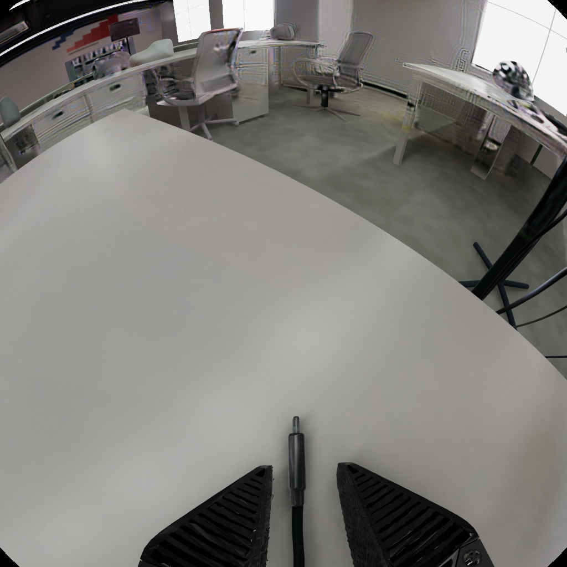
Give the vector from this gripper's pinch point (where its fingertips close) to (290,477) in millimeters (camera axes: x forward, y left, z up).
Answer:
(7, 5, -10)

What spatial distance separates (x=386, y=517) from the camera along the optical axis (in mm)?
47

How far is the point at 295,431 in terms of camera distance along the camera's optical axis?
0.326 feet

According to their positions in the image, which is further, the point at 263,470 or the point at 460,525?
the point at 263,470

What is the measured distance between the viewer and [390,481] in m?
0.062

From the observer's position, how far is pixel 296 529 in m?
0.076

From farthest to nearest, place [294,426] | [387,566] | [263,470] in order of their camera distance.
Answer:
[294,426], [263,470], [387,566]

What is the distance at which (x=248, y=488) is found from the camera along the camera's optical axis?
0.063m

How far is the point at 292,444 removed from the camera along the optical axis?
0.095 m

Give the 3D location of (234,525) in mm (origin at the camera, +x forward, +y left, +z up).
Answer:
(47, 12, -61)

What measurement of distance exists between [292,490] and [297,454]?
0.052 feet

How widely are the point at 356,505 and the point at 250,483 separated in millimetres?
33

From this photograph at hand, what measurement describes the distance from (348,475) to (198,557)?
52 mm

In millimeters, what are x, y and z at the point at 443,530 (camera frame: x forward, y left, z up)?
(37, -40, -62)

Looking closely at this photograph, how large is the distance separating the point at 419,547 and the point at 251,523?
0.139 ft

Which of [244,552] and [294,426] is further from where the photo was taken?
[294,426]

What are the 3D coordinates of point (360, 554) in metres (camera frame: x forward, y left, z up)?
(0.044, -0.021, -0.075)

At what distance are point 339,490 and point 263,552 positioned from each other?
38 millimetres

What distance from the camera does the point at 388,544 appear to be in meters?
0.038

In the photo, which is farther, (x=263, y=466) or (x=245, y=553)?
(x=263, y=466)

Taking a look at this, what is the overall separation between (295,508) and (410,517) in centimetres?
5.6

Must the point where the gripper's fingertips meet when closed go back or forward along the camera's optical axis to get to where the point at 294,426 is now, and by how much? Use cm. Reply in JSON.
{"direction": "forward", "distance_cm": 2.1}

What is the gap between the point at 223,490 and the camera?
6.1 cm

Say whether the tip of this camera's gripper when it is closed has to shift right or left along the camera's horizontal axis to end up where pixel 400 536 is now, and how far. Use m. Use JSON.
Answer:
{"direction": "right", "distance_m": 0.021}

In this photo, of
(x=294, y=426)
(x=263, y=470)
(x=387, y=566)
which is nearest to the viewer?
(x=387, y=566)

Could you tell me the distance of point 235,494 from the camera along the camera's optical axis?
6.1 cm

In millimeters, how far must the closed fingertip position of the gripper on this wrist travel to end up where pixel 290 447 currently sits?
15
